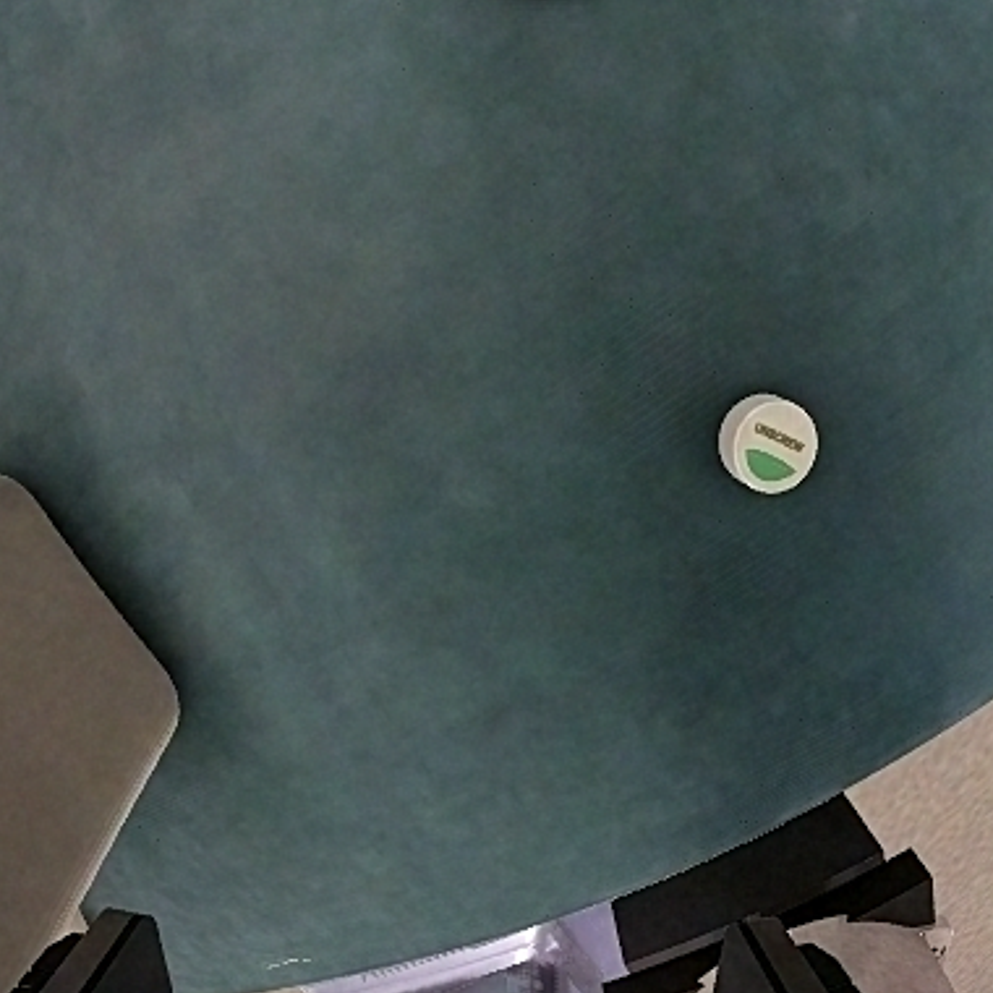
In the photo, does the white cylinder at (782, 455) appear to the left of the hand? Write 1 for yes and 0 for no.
0

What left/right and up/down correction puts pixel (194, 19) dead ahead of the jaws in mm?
89 to the left; 225 up

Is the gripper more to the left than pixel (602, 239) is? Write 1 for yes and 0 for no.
1

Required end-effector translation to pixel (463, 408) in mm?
4 to the right; 90 up; 143 forward

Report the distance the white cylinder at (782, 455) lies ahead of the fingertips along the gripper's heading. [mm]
130

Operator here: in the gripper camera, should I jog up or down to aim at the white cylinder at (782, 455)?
up

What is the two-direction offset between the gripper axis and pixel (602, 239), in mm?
48 to the right; 145 up

